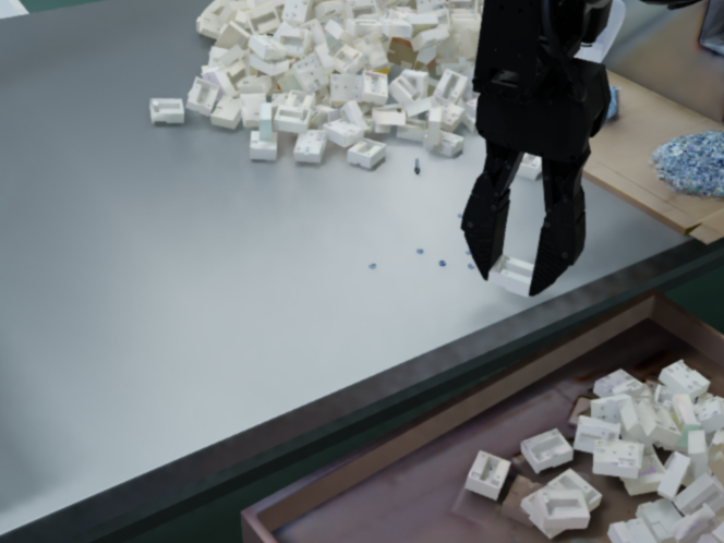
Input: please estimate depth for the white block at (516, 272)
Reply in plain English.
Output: The white block at (516, 272) has a depth from the camera of 74.6 centimetres.
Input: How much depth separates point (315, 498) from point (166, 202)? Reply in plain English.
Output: The depth gap between point (315, 498) and the farther point (166, 202) is 15.1 centimetres.
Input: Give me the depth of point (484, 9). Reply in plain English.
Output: The camera is separated from point (484, 9) by 56.9 centimetres.
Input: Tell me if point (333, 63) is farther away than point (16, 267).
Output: Yes.
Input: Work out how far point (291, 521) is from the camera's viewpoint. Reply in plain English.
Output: The camera sees point (291, 521) at a depth of 72.1 centimetres.
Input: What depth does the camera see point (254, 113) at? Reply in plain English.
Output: The camera sees point (254, 113) at a depth of 97.8 centimetres.
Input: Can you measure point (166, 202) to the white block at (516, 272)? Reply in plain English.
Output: The distance separating point (166, 202) and the white block at (516, 272) is roughly 34.7 centimetres.
